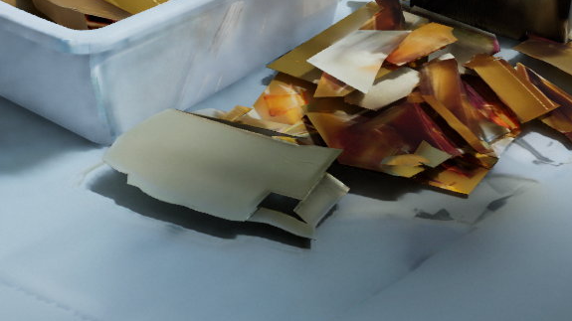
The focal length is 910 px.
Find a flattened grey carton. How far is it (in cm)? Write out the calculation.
Location: (227, 172)
Edge pixels: (113, 143), (342, 196)
Span in pixels = sqrt((342 - 113)^2 + (196 - 143)^2) = 235 px
Physical span ≈ 15.4 cm
Distance = focal length * physical span / span in pixels = 910 * 15.4 / 235 = 59.6 cm
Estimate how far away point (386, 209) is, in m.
0.58
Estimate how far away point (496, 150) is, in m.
0.62
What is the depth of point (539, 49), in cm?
72.6
